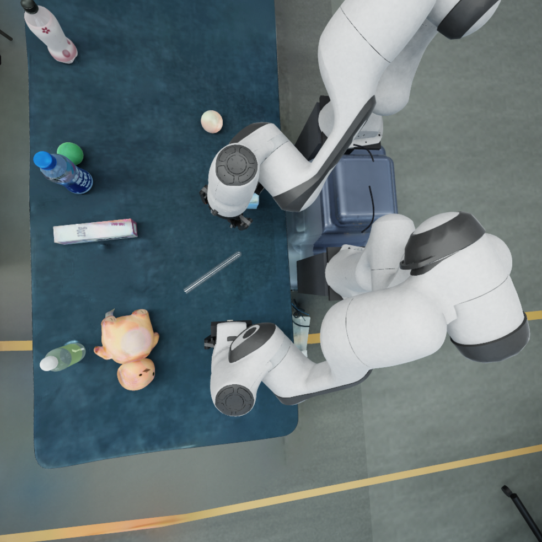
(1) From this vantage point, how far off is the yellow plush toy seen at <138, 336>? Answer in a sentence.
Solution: From the viewpoint of this photo, the yellow plush toy seen at <138, 336> is 38.2 inches away.
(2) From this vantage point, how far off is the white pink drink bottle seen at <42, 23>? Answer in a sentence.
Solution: From the viewpoint of this photo, the white pink drink bottle seen at <42, 23> is 35.7 inches away.
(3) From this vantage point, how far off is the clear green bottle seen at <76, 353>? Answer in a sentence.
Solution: From the viewpoint of this photo, the clear green bottle seen at <76, 353> is 38.7 inches away.
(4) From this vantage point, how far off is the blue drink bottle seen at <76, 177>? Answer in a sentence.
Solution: From the viewpoint of this photo, the blue drink bottle seen at <76, 177> is 37.9 inches away.
